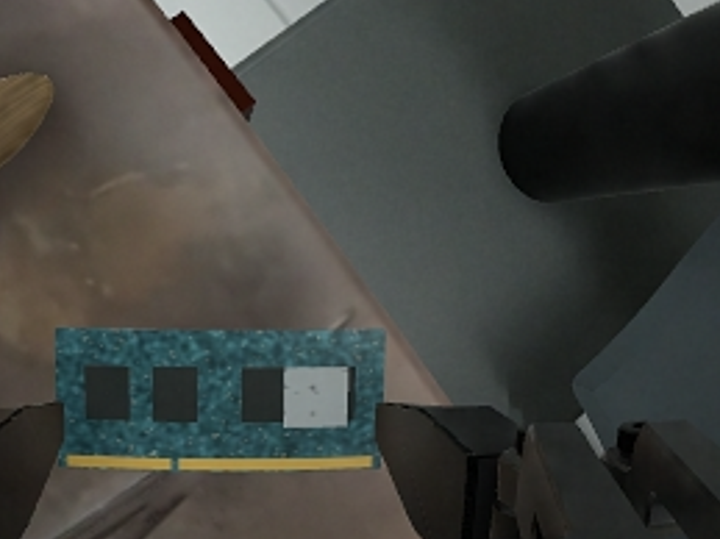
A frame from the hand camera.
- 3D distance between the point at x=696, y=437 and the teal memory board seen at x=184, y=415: 10.2 cm
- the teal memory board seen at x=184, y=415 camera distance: 14.3 cm
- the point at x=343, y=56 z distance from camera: 76.4 cm
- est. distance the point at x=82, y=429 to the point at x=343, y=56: 67.7 cm
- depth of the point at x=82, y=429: 14.0 cm
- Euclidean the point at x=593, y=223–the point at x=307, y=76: 37.1 cm
